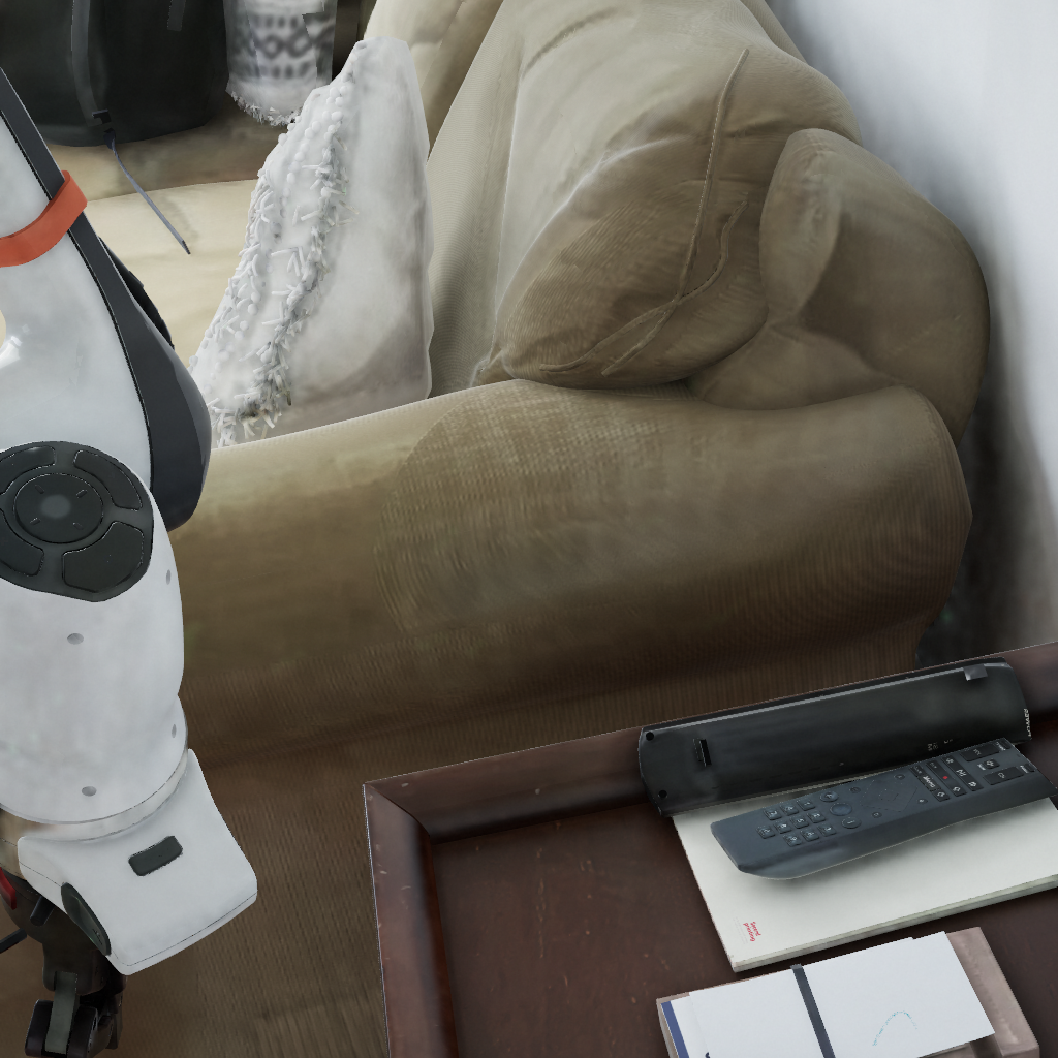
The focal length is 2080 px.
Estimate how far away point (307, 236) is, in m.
1.489
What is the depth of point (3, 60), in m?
2.425
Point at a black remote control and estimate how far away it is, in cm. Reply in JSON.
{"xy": [822, 841], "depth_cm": 105.3}
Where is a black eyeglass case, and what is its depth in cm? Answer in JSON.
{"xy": [843, 746], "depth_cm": 111.5}
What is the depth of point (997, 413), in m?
1.474
